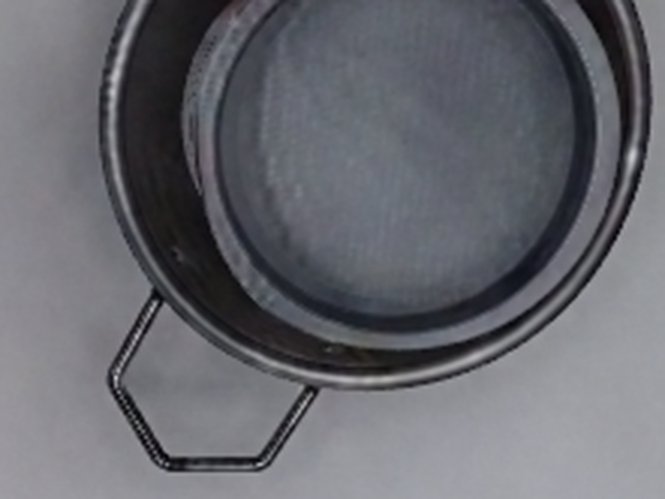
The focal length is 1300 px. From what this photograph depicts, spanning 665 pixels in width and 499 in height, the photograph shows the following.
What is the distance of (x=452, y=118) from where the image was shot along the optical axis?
0.695 feet

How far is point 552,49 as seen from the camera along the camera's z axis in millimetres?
213

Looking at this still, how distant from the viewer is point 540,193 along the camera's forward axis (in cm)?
21.6

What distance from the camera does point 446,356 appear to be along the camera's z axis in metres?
0.246

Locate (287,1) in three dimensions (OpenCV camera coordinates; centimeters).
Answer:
(-0.7, -3.9, 20.4)

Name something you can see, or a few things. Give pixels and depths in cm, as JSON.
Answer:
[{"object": "tin can", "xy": [320, 163], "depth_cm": 21.0}]

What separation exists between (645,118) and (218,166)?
8.3 centimetres

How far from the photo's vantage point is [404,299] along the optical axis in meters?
0.216

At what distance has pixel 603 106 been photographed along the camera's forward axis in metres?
0.208

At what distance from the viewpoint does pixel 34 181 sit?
10.24 inches

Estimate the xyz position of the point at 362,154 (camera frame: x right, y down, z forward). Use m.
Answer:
(0.005, -0.015, 0.211)

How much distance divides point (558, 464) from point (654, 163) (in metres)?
0.067

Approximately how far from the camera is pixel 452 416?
0.279 meters
